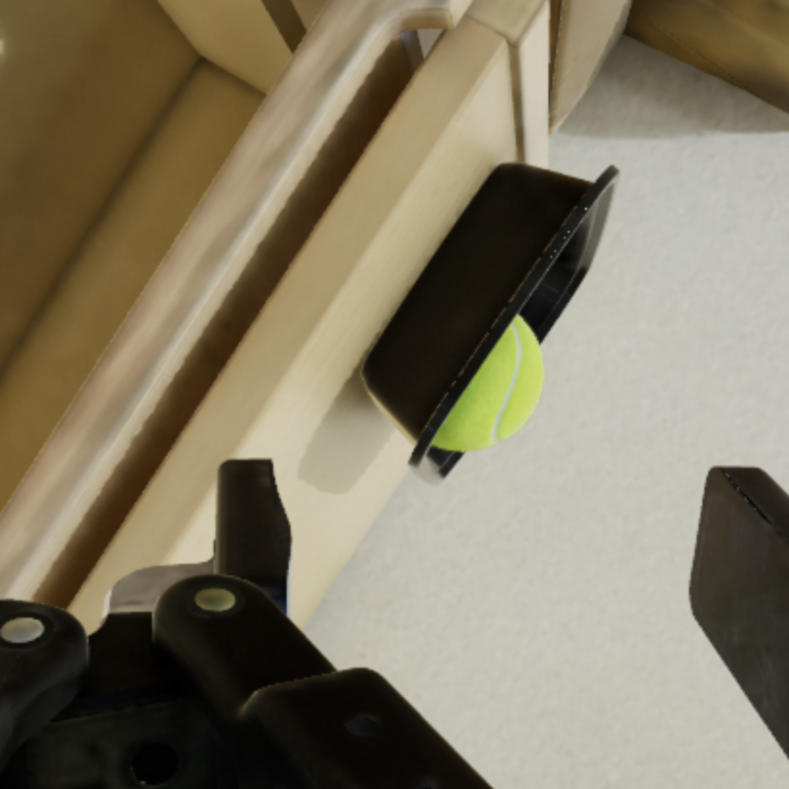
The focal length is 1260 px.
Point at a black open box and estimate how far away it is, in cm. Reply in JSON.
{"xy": [470, 279], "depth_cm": 50.4}
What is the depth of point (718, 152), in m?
0.908
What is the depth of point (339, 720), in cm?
9.6
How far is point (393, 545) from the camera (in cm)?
94.5
